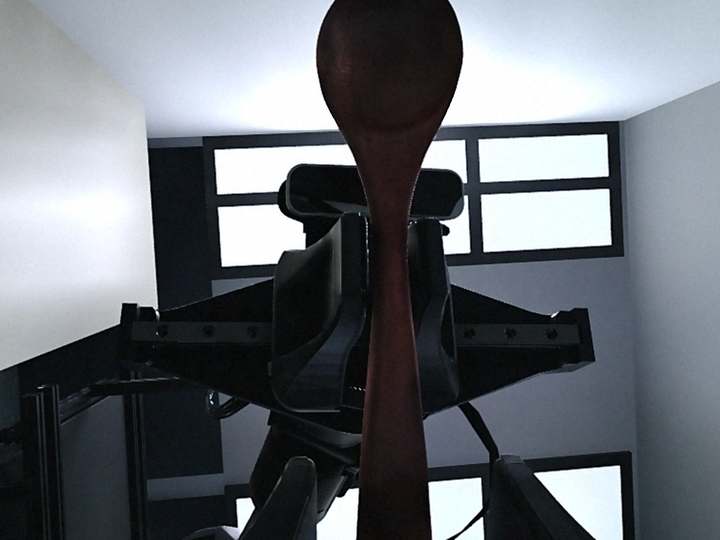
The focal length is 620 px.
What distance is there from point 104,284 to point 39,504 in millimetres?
622

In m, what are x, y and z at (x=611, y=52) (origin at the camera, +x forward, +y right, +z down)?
(1.812, 0.741, -0.639)

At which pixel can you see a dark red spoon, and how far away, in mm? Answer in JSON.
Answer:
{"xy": [368, 74], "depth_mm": 179}

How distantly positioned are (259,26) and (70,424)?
0.994 m

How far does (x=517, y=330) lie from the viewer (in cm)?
21.8

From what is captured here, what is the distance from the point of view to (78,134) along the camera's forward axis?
1.473 meters

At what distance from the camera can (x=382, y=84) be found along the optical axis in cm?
17.8

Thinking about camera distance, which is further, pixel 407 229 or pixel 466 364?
pixel 466 364

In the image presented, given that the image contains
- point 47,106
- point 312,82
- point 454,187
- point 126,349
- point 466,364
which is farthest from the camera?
point 312,82

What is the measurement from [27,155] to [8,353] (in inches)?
15.31

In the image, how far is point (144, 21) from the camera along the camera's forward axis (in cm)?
137.8

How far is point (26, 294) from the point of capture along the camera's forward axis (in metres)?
1.156

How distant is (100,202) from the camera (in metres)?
1.609

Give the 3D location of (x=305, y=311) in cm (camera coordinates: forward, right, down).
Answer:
(20.4, -1.8, 1.4)

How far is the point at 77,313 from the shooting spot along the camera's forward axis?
1.403 meters

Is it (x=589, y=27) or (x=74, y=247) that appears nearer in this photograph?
(x=74, y=247)

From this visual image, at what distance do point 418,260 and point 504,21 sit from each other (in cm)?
152.1

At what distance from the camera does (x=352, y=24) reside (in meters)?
0.180
